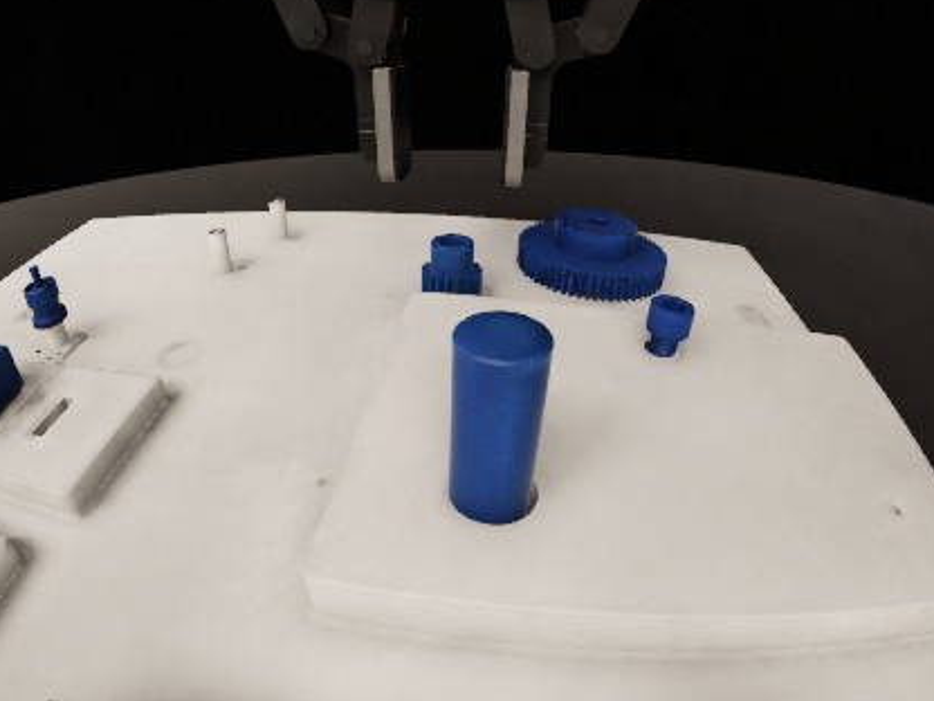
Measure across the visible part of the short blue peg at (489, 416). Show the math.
Real size: about 1.5 cm
Endpoints: (451, 416), (542, 418)
Apparent size = sqrt((542 - 451)^2 + (418 - 416)^2) = 91 px
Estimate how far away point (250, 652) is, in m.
0.091
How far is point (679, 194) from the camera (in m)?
0.341
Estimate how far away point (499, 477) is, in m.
0.092
